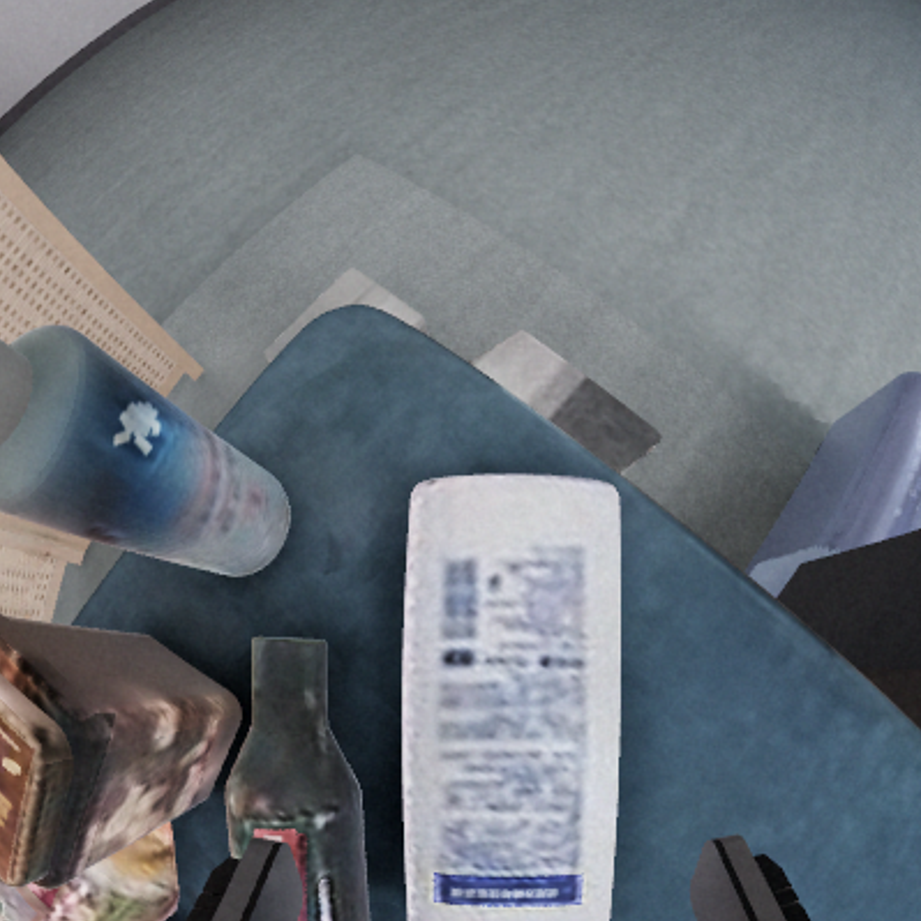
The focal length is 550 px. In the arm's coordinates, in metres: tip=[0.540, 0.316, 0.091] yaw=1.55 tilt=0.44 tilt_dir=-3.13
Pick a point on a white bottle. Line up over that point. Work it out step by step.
White bottle: at (520, 566)
Spot straight below the gripper: (498, 783)
Gap right in the image ≈ 0.008 m
Gap up in the image ≈ 0.072 m
Image right, in the arm's axes = (cos(yaw), sin(yaw)) = (cos(1.55), sin(1.55)) = (0.021, 1.000)
Image up, in the arm's axes = (-sin(yaw), cos(yaw)) = (-1.000, 0.021)
Move = gap right · image right + gap up · image up = 0.008 · (0.021, 1.000) + 0.072 · (-1.000, 0.021) = (-0.072, 0.010) m
New position = tip + move = (0.540, 0.316) + (-0.072, 0.010) = (0.468, 0.326) m
Length of the move = √((-0.072)² + 0.010²) = 0.073 m
Already lined up (within 0.02 m)? 0.073 ≥ 0.02, so no
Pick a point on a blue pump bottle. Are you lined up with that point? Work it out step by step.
Blue pump bottle: at (111, 451)
Spot straight below the gripper: (498, 783)
Gap right in the image ≈ -0.087 m
Gap up in the image ≈ 0.087 m
Image right, in the arm's axes = (cos(yaw), sin(yaw)) = (cos(1.55), sin(1.55)) = (0.021, 1.000)
Image up, in the arm's axes = (-sin(yaw), cos(yaw)) = (-1.000, 0.021)
Move = gap right · image right + gap up · image up = -0.087 · (0.021, 1.000) + 0.087 · (-1.000, 0.021) = (-0.089, -0.085) m
New position = tip + move = (0.540, 0.316) + (-0.089, -0.085) = (0.451, 0.231) m
Length of the move = √((-0.089)² + (-0.085)²) = 0.123 m
Lined up (within 0.02 m)? 0.123 ≥ 0.02, so no
